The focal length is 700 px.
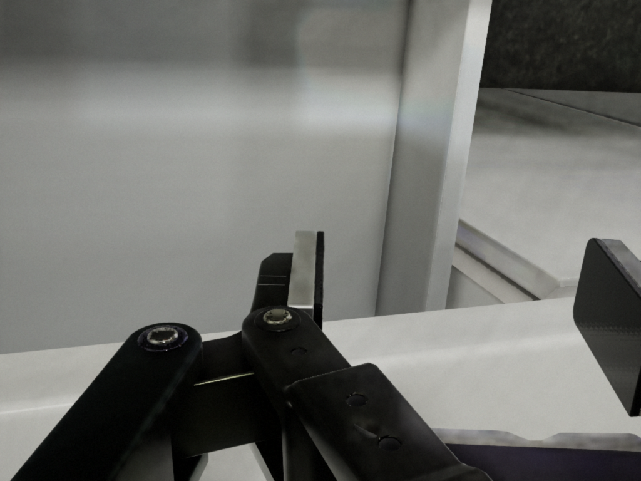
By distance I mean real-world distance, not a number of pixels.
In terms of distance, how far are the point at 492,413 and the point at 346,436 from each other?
0.779 ft

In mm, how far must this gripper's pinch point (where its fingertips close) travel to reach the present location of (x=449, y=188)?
246

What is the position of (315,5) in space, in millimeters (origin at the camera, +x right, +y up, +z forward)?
(-3, 137, 406)

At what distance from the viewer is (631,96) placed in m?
1.185

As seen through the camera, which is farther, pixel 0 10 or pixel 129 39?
pixel 129 39

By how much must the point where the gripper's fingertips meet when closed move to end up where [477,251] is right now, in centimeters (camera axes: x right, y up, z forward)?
(7.0, -0.1, 27.8)

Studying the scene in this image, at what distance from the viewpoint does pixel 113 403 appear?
95 millimetres

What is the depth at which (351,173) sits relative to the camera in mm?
452

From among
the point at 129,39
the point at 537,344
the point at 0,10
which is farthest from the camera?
the point at 129,39

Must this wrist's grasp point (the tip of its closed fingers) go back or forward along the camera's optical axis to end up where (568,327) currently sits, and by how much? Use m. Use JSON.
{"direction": "forward", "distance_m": 0.147}

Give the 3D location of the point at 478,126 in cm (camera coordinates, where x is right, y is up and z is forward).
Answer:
(18.0, 12.9, 79.4)

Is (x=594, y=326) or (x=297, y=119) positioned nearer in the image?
(x=594, y=326)

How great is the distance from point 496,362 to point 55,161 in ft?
0.845

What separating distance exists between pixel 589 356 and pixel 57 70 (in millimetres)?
302

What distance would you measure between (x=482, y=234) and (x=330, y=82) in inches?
5.26

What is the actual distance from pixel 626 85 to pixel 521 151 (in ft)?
2.811

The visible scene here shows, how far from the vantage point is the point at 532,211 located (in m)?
0.489

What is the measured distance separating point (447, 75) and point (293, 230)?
138mm

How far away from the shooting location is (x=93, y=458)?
0.085 meters

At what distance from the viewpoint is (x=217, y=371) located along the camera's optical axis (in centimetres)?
11.1

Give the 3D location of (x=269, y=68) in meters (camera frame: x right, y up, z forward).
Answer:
(-0.030, 0.101, 0.409)

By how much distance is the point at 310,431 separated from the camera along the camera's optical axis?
0.088 meters

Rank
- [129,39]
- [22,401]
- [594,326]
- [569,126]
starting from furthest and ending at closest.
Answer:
[569,126] > [129,39] > [22,401] > [594,326]

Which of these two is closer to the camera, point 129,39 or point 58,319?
point 129,39

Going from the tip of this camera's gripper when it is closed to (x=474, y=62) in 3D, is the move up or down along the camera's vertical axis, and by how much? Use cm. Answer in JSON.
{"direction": "up", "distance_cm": 10.3}

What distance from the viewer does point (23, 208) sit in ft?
1.274

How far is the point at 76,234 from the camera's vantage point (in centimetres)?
40.4
